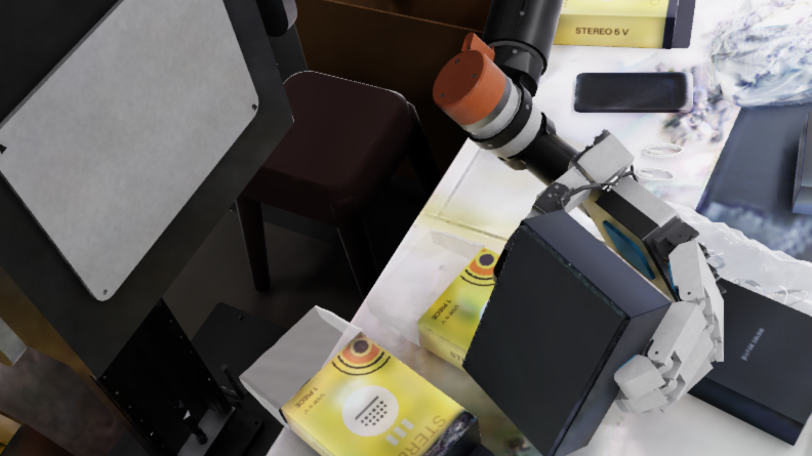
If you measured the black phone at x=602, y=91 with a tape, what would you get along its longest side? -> 0.155m
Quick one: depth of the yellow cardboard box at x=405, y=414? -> 0.951m
